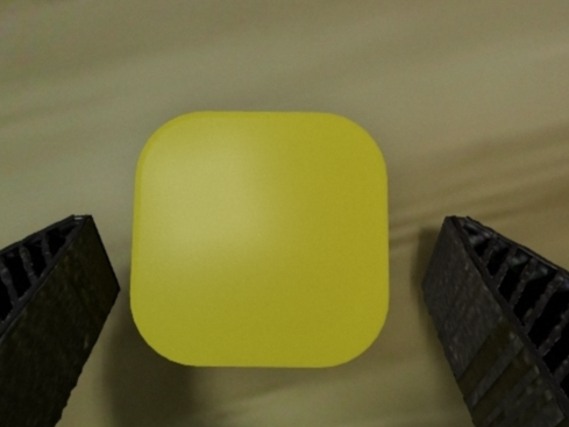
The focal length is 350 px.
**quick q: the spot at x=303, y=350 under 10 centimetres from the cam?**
yes

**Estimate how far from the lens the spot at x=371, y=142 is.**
7.5 centimetres

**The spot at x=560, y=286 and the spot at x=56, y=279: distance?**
9.2 centimetres

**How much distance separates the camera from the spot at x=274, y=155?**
7.5 centimetres

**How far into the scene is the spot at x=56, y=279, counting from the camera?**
6.5 centimetres

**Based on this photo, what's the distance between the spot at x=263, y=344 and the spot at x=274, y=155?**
4.0 centimetres

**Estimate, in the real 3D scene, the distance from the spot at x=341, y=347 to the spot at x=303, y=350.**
0.8 centimetres

